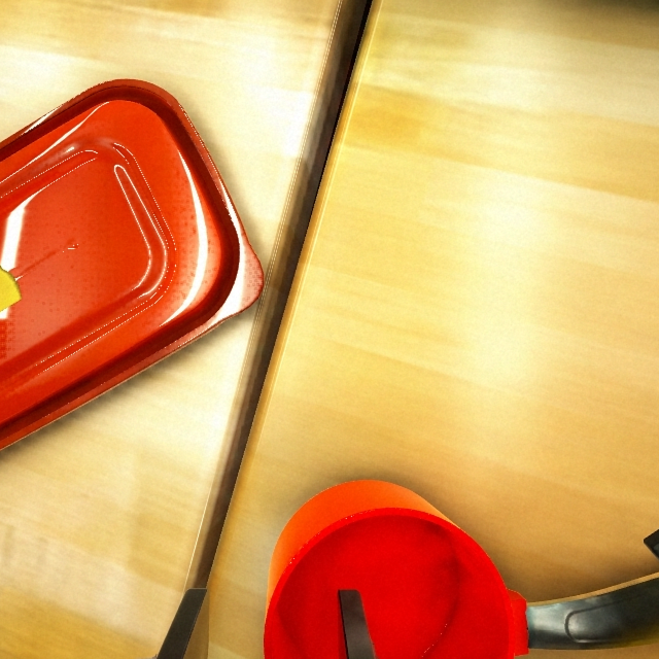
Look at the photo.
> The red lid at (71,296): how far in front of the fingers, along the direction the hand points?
0.041 metres
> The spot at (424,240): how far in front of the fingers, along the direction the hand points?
0.031 metres
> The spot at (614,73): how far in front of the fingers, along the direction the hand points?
0.019 metres
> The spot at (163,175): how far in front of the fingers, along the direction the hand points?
0.035 metres
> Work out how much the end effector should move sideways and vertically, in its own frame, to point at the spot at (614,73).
0.122 metres to the right / 0.181 metres up
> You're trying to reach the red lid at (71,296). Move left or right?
Left
